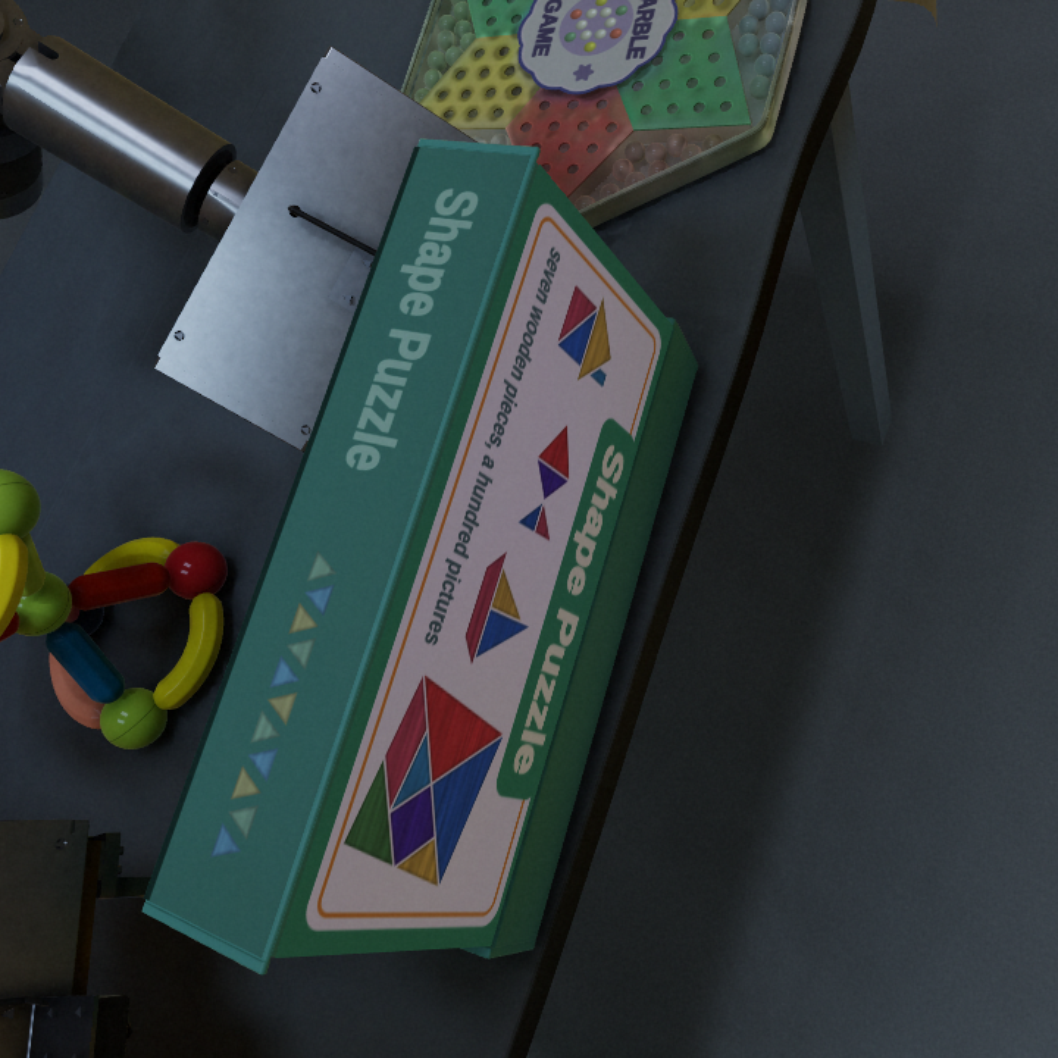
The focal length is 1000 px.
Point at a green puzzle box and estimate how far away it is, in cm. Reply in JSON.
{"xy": [465, 548], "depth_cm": 37.5}
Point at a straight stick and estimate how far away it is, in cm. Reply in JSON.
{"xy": [87, 675], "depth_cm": 53.4}
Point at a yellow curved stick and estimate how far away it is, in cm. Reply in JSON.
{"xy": [5, 591], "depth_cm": 43.5}
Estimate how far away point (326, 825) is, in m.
0.332
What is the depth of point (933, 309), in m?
1.307
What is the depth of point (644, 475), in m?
0.496
